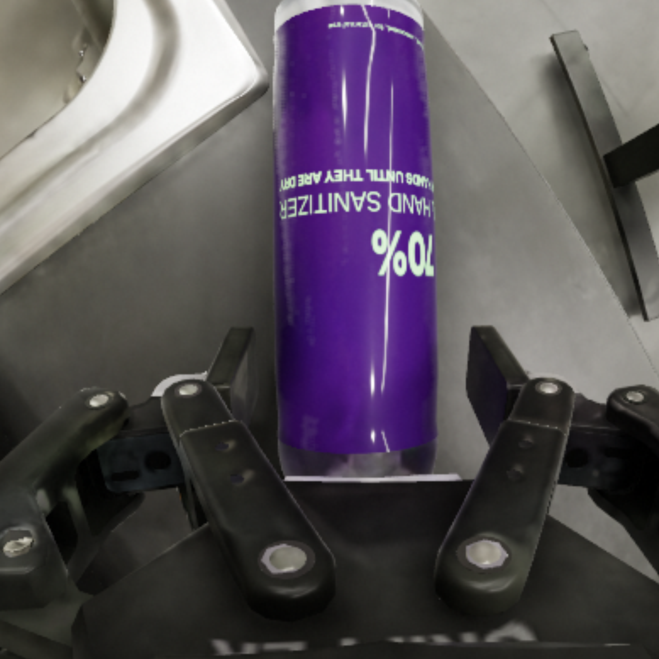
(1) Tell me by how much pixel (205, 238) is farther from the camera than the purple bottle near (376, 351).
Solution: Around 4.6 cm, I think.
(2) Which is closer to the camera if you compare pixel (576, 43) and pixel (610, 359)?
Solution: Pixel (610, 359) is nearer the lens.
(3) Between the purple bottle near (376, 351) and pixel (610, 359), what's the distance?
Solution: approx 10.1 cm
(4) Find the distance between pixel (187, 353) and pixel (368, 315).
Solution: I'd say 7.7 cm.
